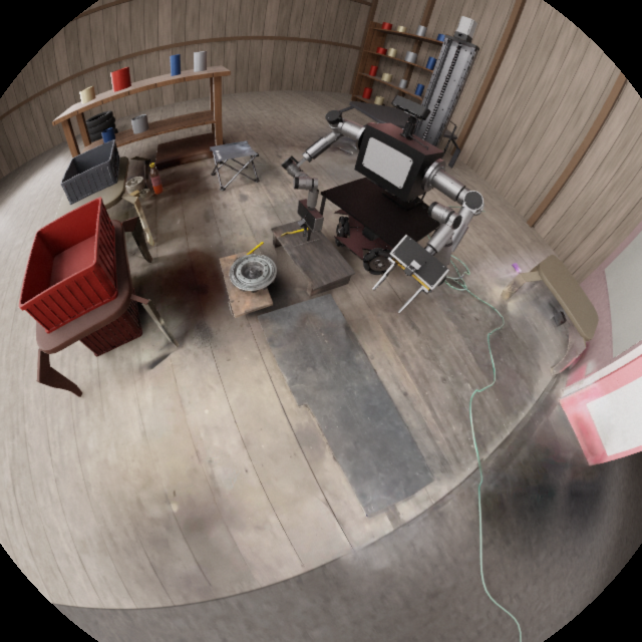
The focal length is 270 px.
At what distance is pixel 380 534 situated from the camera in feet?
2.546

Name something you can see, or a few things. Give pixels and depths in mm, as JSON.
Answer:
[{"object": "dark grey mat", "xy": [389, 451], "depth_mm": 948}, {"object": "low wooden platform", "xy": [331, 274], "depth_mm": 1244}, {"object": "grey metal disc", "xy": [258, 275], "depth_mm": 1157}, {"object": "red crate", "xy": [68, 289], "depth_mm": 555}, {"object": "low table", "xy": [47, 375], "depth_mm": 615}]

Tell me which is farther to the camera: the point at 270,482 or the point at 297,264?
the point at 297,264

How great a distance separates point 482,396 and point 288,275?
45.16 inches

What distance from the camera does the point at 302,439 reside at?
3.072 feet

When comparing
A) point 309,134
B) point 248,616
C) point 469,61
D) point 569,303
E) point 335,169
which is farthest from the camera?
point 309,134

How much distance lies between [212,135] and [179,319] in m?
1.987

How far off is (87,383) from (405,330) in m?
1.521

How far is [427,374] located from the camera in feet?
3.786

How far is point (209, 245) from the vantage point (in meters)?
1.346

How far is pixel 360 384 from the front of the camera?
3.535 ft

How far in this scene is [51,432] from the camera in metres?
0.695

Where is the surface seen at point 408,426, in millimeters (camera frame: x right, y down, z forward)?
(364, 439, 1017)

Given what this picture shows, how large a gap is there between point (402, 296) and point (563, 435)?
137.6cm

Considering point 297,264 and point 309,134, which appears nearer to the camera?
point 297,264

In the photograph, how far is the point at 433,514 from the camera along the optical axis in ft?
2.722

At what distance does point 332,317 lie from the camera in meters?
1.222

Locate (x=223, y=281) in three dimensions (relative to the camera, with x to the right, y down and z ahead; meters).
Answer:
(-0.475, -0.192, 1.240)
